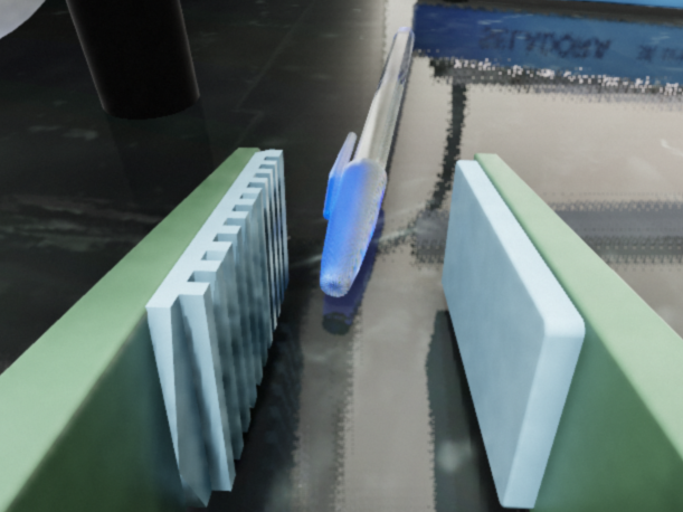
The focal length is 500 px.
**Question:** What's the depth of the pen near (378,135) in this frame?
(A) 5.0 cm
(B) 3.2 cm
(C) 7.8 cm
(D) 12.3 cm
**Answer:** (D) 12.3 cm

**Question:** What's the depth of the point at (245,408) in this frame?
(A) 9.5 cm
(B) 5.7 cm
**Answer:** (B) 5.7 cm

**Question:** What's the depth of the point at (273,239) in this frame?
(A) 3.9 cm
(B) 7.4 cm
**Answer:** (B) 7.4 cm

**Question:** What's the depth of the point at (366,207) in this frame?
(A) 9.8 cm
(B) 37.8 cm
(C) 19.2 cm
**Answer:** (A) 9.8 cm

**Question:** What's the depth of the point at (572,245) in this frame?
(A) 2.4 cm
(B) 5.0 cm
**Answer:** (B) 5.0 cm

